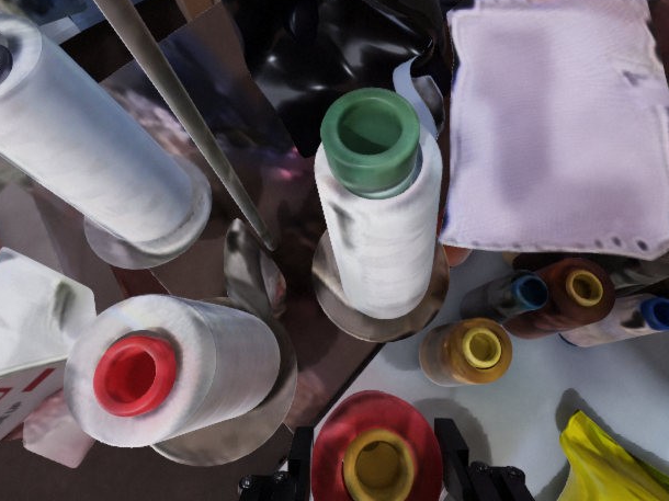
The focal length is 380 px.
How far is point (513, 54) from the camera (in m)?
0.296
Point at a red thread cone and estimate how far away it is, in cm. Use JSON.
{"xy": [370, 469], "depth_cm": 17.0}
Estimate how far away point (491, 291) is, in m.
0.281
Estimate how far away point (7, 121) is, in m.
0.176
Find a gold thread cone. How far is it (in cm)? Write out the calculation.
Location: (461, 361)
Edges: (461, 320), (469, 384)
Span in the image = √((469 - 461)² + (384 - 320)²) = 64 px
Actual span ≈ 4.1 cm
Distance from the camera = focal length × actual span / span in the image = 380 × 4.1 / 64 = 24.3 cm
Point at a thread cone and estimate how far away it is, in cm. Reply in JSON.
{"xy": [518, 291], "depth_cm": 25.4}
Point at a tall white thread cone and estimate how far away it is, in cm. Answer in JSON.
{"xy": [29, 118], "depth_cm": 18.0}
